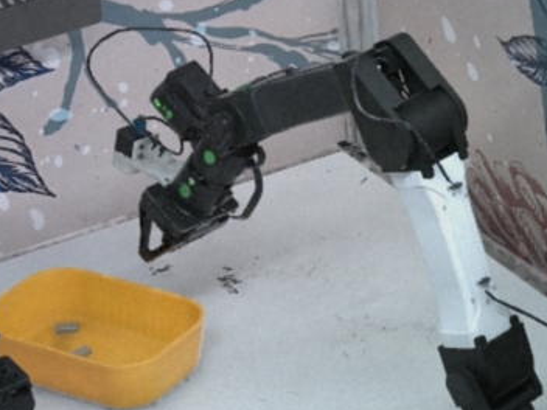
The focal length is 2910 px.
Find the depth of the yellow container seen at <160, 351>. approx. 3.18 m
How far is the spot at <473, 306> from me, looking through this camera? approx. 2.94 m
From the camera, how far is the spot at <470, 27>? approx. 3.42 m
Judge whether the spot at <344, 24> lies more than 2 m away from the camera. (Y/N) Y
